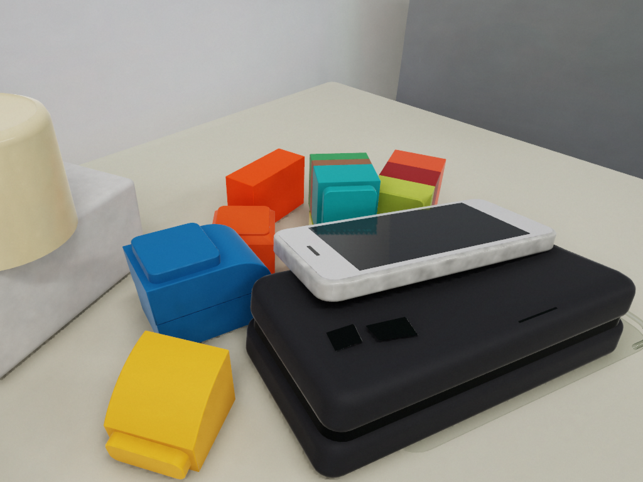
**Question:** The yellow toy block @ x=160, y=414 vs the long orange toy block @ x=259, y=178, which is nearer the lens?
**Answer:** the yellow toy block

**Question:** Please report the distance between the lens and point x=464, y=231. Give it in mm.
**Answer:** about 234 mm

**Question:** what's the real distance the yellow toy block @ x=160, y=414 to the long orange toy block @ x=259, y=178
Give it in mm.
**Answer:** about 145 mm

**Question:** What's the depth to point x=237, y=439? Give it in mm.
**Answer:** about 182 mm

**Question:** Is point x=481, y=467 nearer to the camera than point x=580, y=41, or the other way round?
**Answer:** point x=481, y=467

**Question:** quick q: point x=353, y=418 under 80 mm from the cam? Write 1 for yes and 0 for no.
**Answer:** 0

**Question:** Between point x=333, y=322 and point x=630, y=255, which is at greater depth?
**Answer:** point x=630, y=255

